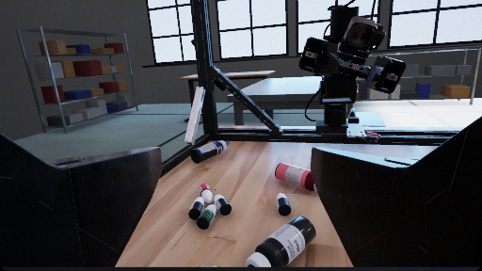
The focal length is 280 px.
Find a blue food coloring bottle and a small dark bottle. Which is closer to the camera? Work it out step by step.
Blue food coloring bottle: pixel (201, 154), depth ≈ 63.6 cm
Small dark bottle: pixel (222, 203), depth ≈ 42.3 cm
Comparison: 42.3 < 63.6
Closer: small dark bottle
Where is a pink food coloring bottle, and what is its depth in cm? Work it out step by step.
Position in the image: (297, 175)
Opposite edges: (293, 185), (299, 167)
Span in pixels = √((299 − 293)² + (185 − 167)²) = 19 px
Physical span ≈ 3.3 cm
Distance = focal length × physical span ÷ span in pixels = 280 × 3.3 ÷ 19 = 48.6 cm
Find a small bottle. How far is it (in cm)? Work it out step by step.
Position in the image: (285, 209)
Opposite edges: (283, 197), (283, 216)
Span in pixels = 216 − 197 = 19 px
Physical span ≈ 2.7 cm
Distance = focal length × physical span ÷ span in pixels = 280 × 2.7 ÷ 19 = 39.8 cm
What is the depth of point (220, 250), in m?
0.35
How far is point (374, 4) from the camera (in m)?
0.57
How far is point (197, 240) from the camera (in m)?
0.37
